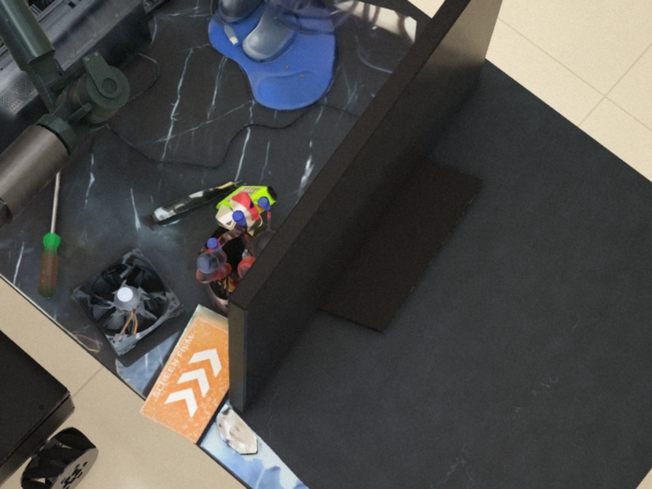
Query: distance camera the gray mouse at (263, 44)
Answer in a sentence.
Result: That's 8.0 ft.
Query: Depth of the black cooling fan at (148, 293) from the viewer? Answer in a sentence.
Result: It's about 7.4 ft away.
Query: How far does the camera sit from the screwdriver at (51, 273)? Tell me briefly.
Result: 7.4 ft.
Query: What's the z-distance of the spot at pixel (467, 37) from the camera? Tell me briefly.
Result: Depth: 7.0 ft.
